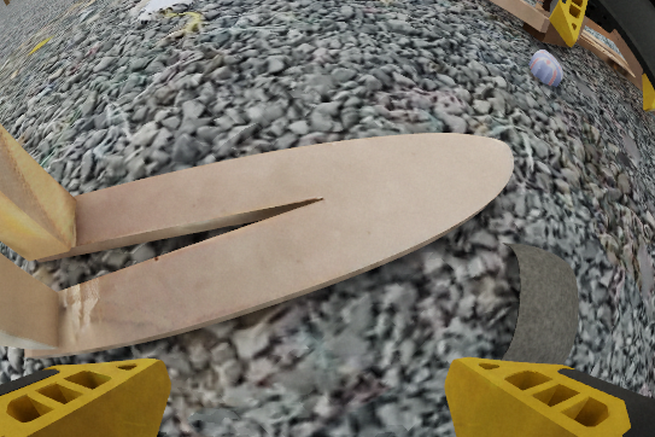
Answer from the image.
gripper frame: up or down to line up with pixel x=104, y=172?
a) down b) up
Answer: b) up
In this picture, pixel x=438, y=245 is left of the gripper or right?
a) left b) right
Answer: b) right
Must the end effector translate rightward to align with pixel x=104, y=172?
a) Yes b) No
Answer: b) No
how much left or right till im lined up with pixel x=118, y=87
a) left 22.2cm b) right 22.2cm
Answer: a) left 22.2cm
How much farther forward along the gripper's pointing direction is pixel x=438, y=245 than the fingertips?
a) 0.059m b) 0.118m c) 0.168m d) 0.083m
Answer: b) 0.118m
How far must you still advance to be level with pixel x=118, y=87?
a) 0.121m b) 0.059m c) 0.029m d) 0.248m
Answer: d) 0.248m
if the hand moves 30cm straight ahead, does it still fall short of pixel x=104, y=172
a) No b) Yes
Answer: a) No
